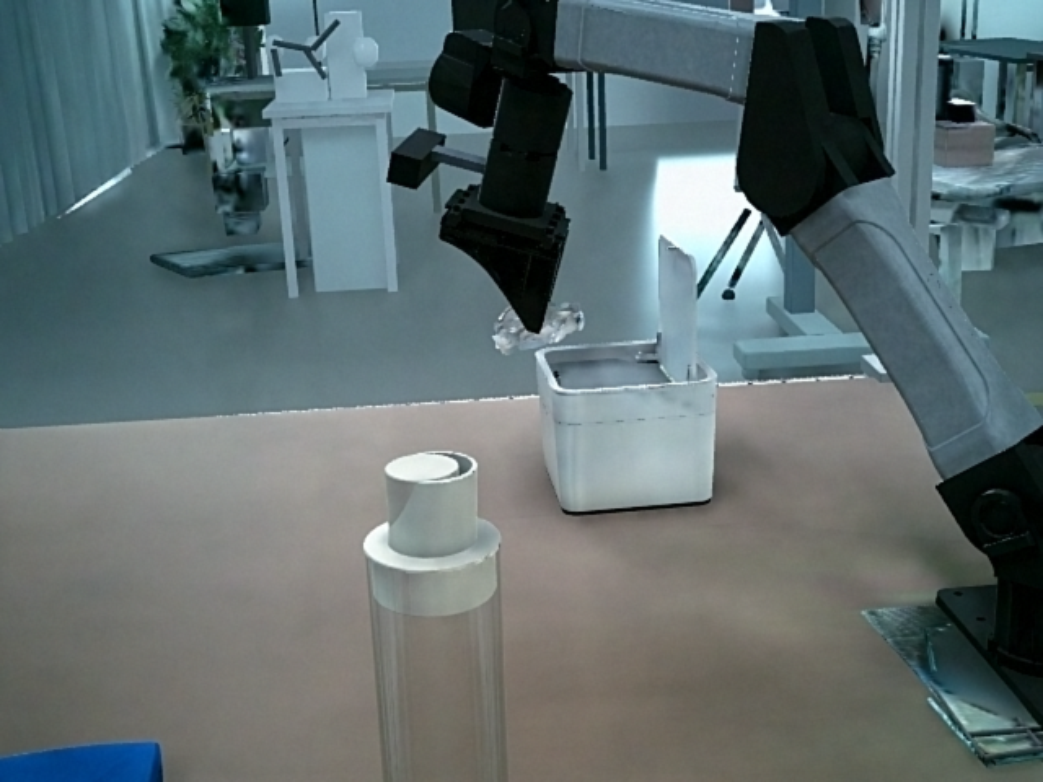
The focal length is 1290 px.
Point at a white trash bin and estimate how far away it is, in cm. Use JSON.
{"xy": [608, 434], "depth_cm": 112.1}
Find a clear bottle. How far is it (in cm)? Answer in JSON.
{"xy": [418, 732], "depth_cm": 56.3}
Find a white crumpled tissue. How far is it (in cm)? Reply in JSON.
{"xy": [569, 321], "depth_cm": 109.5}
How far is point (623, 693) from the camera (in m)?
0.856
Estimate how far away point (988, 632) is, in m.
0.865
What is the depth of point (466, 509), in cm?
55.0
